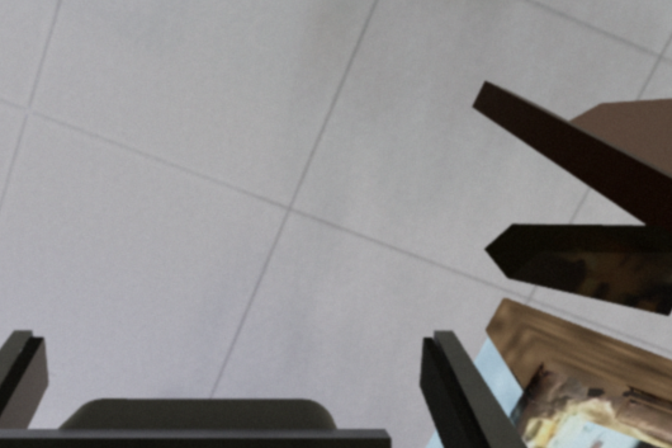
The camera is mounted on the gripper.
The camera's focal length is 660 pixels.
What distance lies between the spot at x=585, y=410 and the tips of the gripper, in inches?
9.3
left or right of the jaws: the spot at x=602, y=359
right
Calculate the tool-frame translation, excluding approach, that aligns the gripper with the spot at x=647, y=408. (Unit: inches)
7.3 right, 4.5 down
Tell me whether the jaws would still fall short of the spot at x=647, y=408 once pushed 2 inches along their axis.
yes
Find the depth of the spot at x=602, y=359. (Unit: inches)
12.7
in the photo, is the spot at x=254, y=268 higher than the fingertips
yes
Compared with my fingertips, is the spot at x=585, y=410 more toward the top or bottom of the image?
bottom
